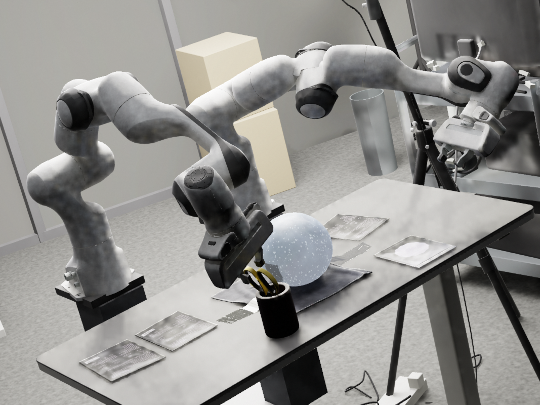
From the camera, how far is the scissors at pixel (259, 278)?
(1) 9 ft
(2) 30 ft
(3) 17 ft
(1) 9 ft
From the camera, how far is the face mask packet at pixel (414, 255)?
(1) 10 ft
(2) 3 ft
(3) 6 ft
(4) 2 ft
(1) 10 ft
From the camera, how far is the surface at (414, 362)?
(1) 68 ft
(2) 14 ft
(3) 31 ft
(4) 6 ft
(2) 14 ft
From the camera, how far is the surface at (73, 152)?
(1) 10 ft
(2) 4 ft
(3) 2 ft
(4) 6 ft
(1) 10 ft
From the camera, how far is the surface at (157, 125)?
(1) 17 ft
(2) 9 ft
(2) 9 ft
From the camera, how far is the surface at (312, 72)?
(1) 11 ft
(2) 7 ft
(1) 11 ft
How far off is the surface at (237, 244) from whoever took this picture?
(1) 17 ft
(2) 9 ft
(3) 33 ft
(2) 9 ft
